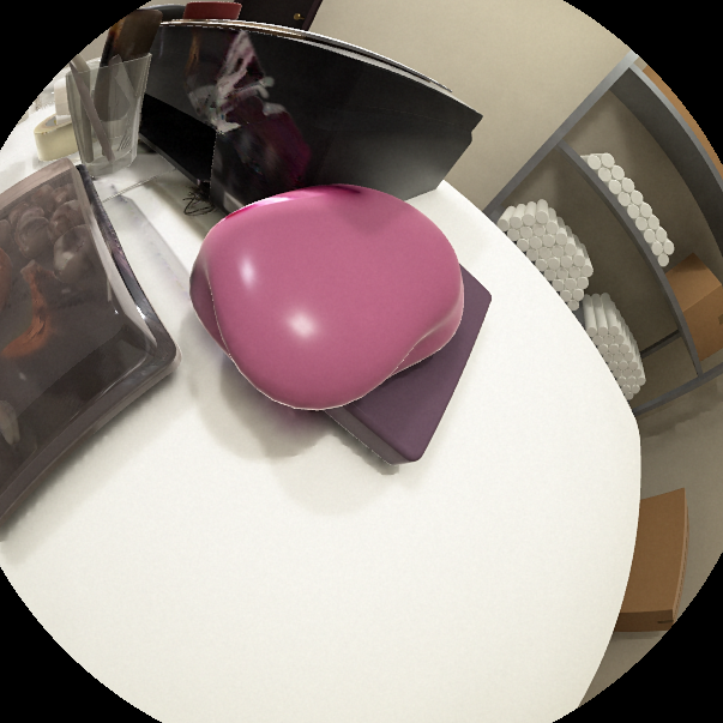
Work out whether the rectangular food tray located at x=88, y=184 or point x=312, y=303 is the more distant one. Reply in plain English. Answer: Looks like the rectangular food tray located at x=88, y=184.
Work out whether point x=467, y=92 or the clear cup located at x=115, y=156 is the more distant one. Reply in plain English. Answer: Looks like point x=467, y=92.
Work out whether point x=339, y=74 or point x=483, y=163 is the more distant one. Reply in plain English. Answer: Looks like point x=483, y=163.
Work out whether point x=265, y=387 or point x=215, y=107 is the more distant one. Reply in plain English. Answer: Looks like point x=215, y=107.
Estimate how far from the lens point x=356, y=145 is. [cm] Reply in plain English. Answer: It's 14.7 cm away.
